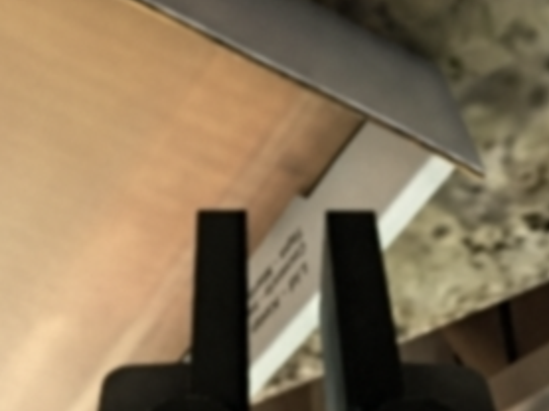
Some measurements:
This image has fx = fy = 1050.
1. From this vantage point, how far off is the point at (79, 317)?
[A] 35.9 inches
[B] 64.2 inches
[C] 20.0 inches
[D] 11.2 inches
D
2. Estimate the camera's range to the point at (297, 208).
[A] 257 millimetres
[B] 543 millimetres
A
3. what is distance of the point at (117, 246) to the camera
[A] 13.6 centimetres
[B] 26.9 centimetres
B
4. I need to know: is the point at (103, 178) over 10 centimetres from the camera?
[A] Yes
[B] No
A
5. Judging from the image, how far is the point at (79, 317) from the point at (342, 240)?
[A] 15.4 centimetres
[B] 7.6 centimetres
A
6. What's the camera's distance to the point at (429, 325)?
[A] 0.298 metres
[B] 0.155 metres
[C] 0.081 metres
A
